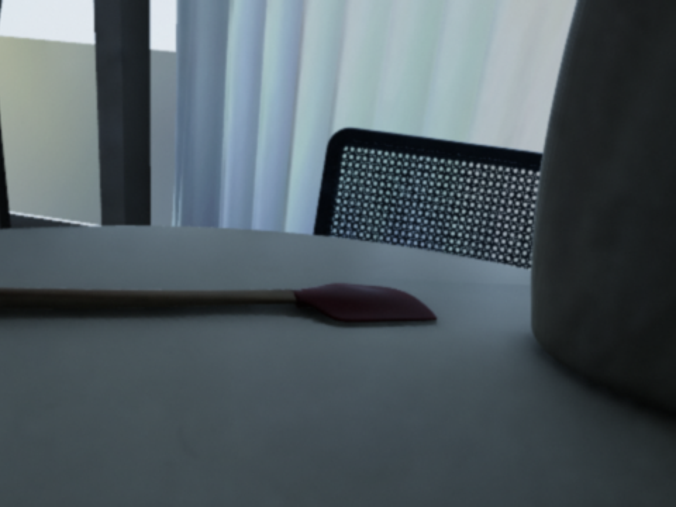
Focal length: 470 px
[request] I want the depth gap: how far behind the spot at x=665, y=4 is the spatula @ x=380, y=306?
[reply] ~11.6 cm
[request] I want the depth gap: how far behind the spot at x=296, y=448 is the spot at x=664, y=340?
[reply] ~6.0 cm
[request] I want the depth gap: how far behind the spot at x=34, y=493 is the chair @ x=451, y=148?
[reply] ~74.9 cm
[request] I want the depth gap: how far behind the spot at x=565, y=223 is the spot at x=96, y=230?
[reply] ~16.5 cm
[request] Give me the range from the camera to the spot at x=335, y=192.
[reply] ~94.2 cm
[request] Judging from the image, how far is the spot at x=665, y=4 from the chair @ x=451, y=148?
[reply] ~67.5 cm
